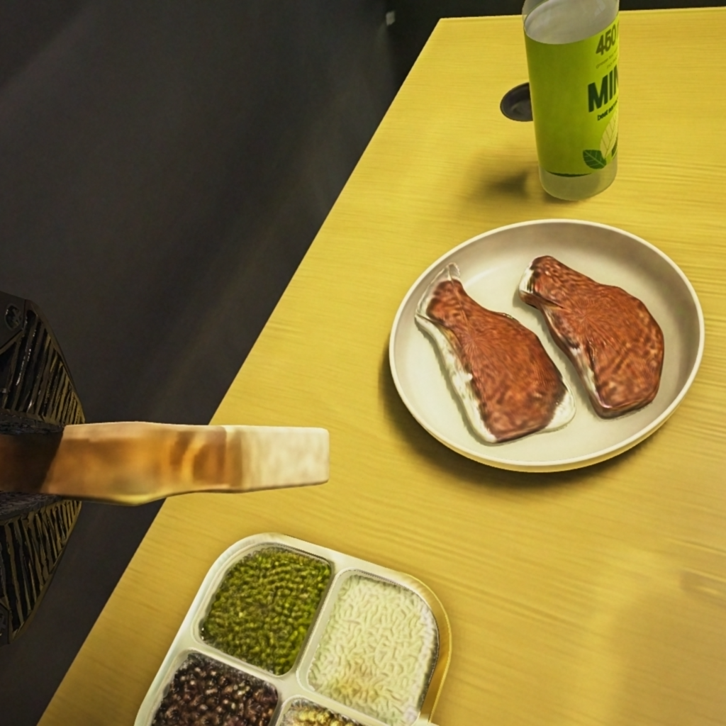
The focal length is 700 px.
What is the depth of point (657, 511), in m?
0.422
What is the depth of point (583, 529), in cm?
42.8
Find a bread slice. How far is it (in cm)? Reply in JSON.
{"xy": [264, 457], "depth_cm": 19.7}
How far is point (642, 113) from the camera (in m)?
0.624
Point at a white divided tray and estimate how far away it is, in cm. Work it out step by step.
Position in the image: (299, 689)
Opposite edges: (292, 536), (292, 701)
Span in pixels = 701 - 536 = 165 px
Real span ≈ 9.8 cm
Depth = focal length * real span / span in pixels = 700 * 9.8 / 165 = 41.6 cm
